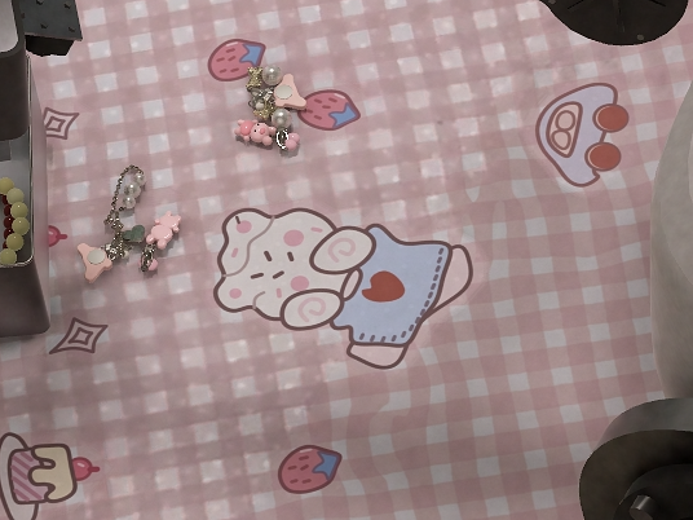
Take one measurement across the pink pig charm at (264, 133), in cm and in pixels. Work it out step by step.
Actual size ≈ 3.5 cm
Edge pixels: (239, 127), (298, 142)
Size in pixels = √((298 − 239)² + (142 − 127)²) = 61 px
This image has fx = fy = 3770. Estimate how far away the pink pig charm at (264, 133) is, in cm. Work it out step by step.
Distance from the camera = focal length × actual size / size in pixels = 3770 × 3.5 / 61 = 216.3 cm
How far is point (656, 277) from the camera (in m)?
1.369
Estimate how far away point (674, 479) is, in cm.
134.2
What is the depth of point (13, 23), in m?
1.893
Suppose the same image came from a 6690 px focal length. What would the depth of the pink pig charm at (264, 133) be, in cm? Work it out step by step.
Distance from the camera = focal length × actual size / size in pixels = 6690 × 3.5 / 61 = 383.9 cm
